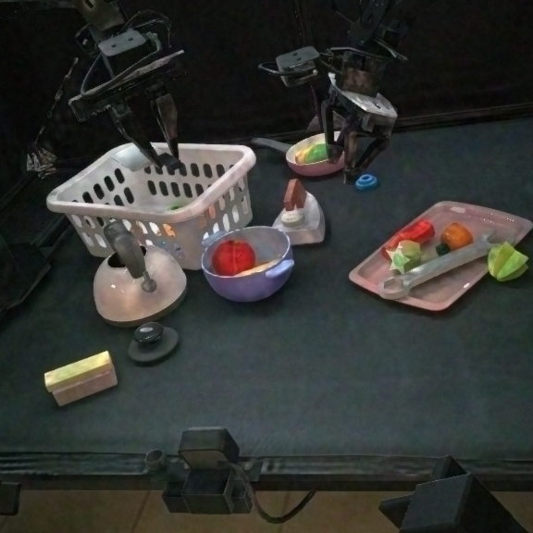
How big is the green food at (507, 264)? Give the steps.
Physical span ≈ 4.6 cm
Edge pixels: (489, 251), (521, 274)
Span in the image = √((521 - 489)² + (274 - 251)²) = 39 px
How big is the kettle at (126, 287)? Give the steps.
Physical span ≈ 11.5 cm
Edge pixels: (105, 320), (154, 246)
Span in the image = √((154 - 105)² + (320 - 246)²) = 89 px
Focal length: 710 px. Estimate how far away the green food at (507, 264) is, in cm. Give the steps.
Distance = focal length · physical span / span in the image = 710 · 4.6 / 39 = 83.7 cm
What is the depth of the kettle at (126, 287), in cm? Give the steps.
Distance = focal length · physical span / span in the image = 710 · 11.5 / 89 = 91.7 cm
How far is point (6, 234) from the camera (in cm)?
123.4
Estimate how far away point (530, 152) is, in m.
1.102
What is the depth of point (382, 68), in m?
0.851
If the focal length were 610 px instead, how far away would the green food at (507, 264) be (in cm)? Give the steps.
Distance = focal length · physical span / span in the image = 610 · 4.6 / 39 = 71.9 cm
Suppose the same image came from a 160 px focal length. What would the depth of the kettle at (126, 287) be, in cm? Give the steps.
Distance = focal length · physical span / span in the image = 160 · 11.5 / 89 = 20.7 cm
